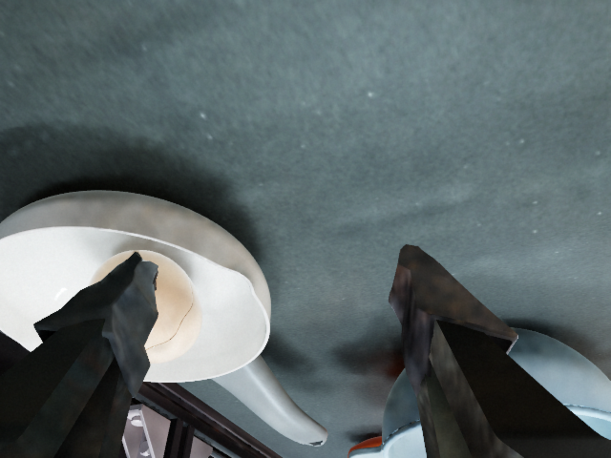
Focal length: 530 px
the surface at (396, 43) side relative to gripper (left/right)	right
finger-to-surface at (403, 100) gap (mm)	75
the surface at (514, 138) side-to-side offset from the jaws (mm; count right as positive)	+77
